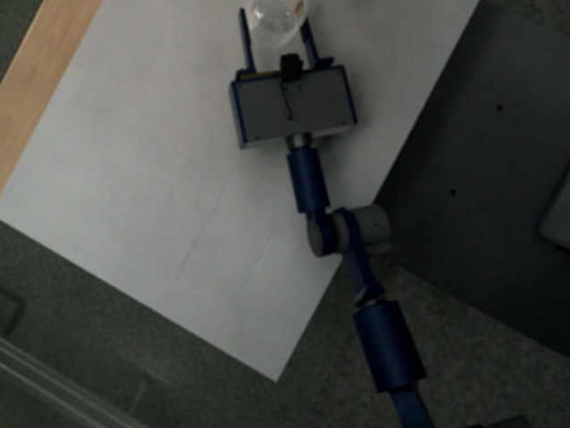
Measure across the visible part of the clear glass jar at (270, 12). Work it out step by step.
Real size ~ 8.1 cm
Opposite edges: (245, 12), (307, 12)
Apparent size = 307 - 245 = 62 px
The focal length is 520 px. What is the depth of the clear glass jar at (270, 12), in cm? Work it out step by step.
Distance from the camera = focal length * real size / apparent size = 520 * 8.1 / 62 = 67.9 cm
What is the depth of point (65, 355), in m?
1.405
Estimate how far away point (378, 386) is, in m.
0.578
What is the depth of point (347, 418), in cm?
132.0
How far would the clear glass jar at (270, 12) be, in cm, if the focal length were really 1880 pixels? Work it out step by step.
Distance from the camera = focal length * real size / apparent size = 1880 * 8.1 / 62 = 245.6 cm
